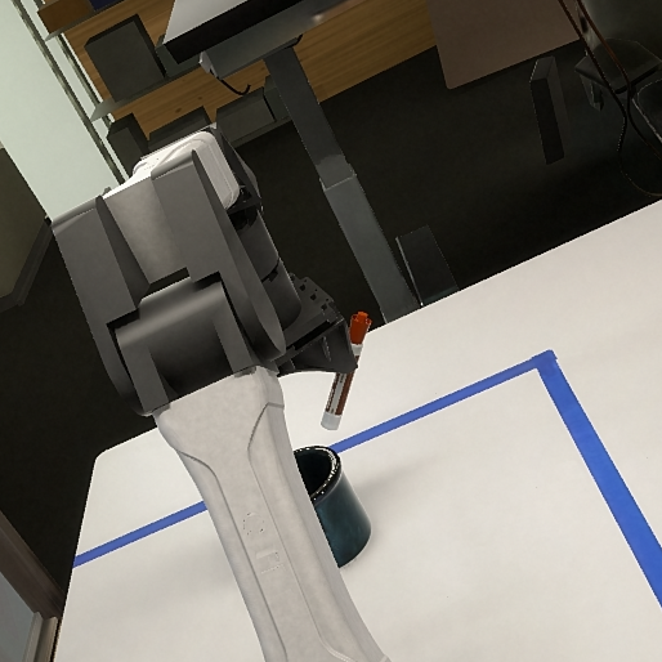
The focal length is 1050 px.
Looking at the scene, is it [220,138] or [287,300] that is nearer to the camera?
[220,138]

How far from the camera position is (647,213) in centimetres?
139.6

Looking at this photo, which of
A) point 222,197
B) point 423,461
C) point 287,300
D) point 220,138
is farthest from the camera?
point 423,461

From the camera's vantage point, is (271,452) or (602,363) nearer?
(271,452)

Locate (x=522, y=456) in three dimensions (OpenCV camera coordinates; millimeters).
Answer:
(197, 129, 1078)

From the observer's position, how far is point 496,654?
34.18 inches

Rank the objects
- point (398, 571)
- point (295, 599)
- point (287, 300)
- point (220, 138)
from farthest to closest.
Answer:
point (398, 571), point (287, 300), point (220, 138), point (295, 599)

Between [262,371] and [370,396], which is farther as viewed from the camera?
[370,396]

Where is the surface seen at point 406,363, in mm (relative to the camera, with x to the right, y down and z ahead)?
(96, 42, 1340)

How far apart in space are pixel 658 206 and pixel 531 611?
69.6 centimetres

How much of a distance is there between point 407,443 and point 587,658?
0.404 meters

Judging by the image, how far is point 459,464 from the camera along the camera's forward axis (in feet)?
3.651

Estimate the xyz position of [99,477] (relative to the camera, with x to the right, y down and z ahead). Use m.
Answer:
(-0.322, 0.204, 1.446)

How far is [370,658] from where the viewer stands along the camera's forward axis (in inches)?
21.39

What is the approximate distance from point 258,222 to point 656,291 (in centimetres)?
58.6

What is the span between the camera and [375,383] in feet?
4.374

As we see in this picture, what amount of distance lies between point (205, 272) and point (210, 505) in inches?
4.96

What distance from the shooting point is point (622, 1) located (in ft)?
7.105

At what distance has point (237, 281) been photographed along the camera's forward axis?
0.564m

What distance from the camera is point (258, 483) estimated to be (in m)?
0.553

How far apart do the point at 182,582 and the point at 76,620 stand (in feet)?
0.453

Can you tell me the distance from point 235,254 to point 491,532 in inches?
20.73

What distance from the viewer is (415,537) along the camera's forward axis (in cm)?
104.2
